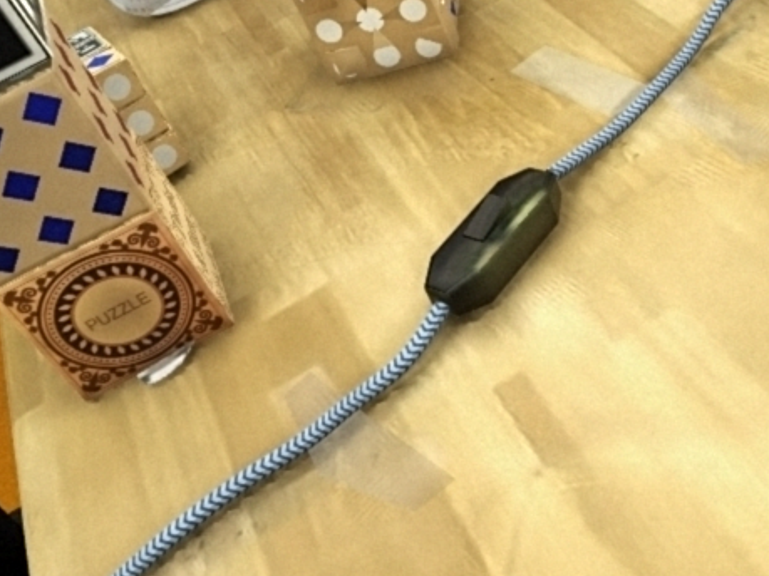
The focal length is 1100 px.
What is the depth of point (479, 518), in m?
0.300
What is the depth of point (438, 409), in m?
0.333
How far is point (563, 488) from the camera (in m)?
0.299
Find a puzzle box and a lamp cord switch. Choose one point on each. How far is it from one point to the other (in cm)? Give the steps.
Puzzle box: pixel (104, 330), depth ≈ 37.1 cm
Lamp cord switch: pixel (515, 213), depth ≈ 36.1 cm
Difference in the image plane ≈ 14.3 cm
Depth difference = 37.1 - 36.1 = 1.0 cm
Distance = √(difference in the image plane² + depth difference²) = √(14.3² + 1.0²) = 14.3 cm
